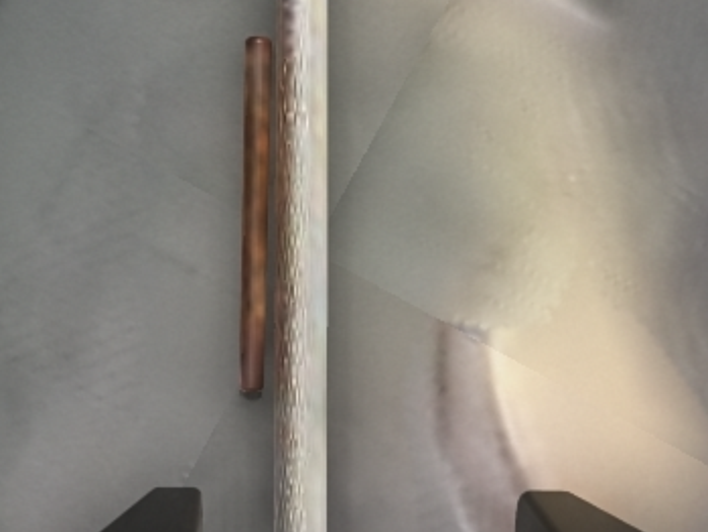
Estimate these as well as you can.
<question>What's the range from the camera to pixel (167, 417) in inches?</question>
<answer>4.9</answer>
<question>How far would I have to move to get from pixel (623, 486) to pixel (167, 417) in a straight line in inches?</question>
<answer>1.8</answer>
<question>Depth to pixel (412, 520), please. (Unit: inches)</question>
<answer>5.0</answer>
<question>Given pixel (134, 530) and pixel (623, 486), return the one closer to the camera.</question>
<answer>pixel (134, 530)</answer>
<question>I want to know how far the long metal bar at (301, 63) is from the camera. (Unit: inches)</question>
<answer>4.6</answer>
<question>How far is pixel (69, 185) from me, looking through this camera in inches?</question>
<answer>4.8</answer>
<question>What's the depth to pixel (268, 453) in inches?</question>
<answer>4.9</answer>
